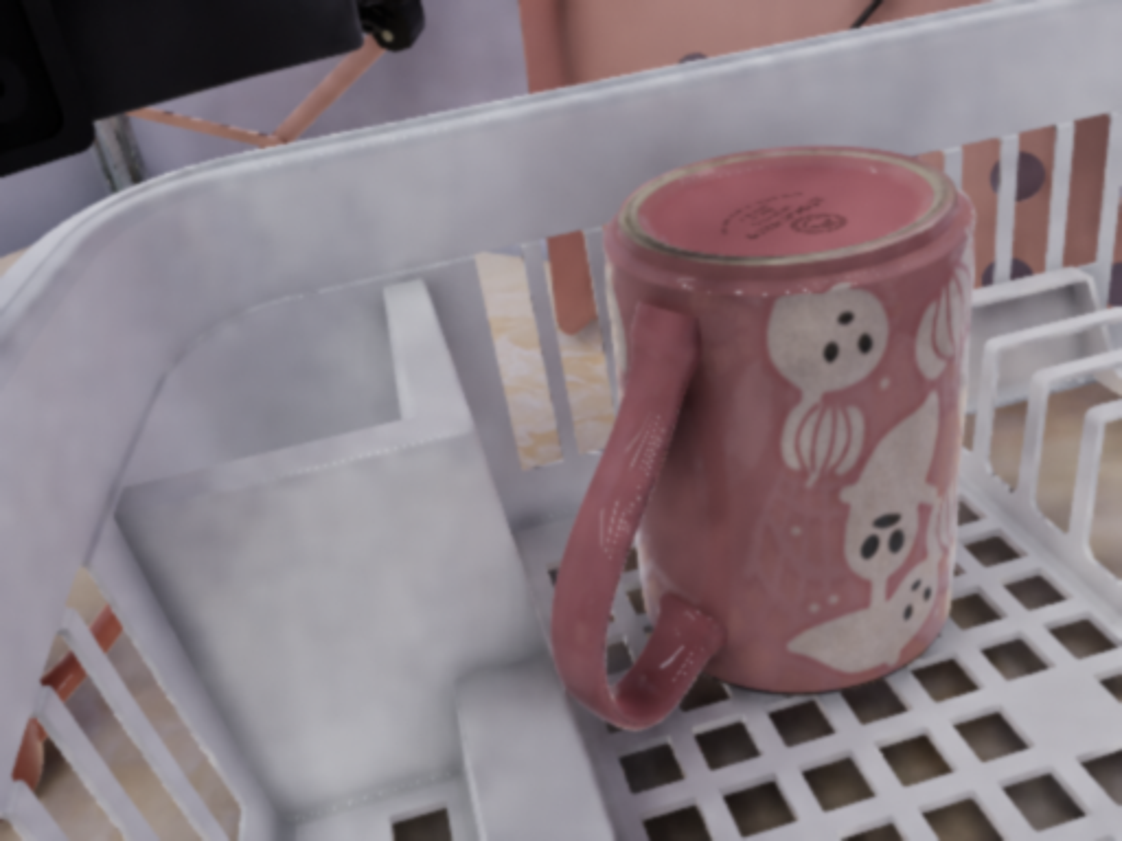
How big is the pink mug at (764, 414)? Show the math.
Real size ≈ 14.3 cm
Endpoints: (745, 689), (784, 146)
Size in pixels = √((784 - 745)² + (689 - 146)²) = 544 px
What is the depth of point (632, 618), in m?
0.299
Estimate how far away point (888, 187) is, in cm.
24.5
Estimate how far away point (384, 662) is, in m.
0.243
